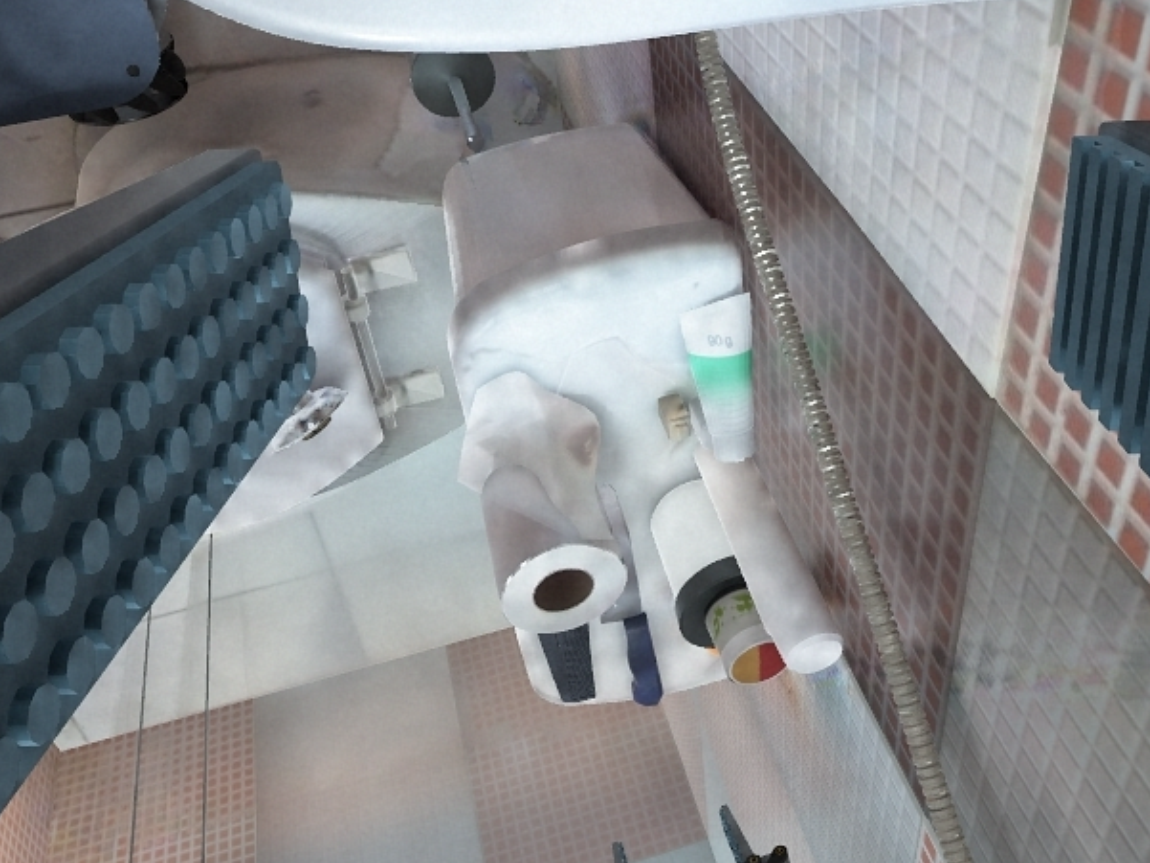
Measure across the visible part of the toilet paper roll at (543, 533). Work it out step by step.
True span ≈ 19.4 cm
Opposite edges: (513, 371), (562, 631)
Span in pixels = sqrt((562 - 513)^2 + (631 - 371)^2) = 265 px
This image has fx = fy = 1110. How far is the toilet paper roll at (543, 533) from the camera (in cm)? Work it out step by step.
Distance = focal length * true span / span in pixels = 1110 * 19.4 / 265 = 81.3 cm
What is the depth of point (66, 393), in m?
0.06
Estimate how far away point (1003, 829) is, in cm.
60.1
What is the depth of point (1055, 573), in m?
0.47
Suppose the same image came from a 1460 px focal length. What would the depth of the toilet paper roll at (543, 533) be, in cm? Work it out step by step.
Distance = focal length * true span / span in pixels = 1460 * 19.4 / 265 = 106.9 cm
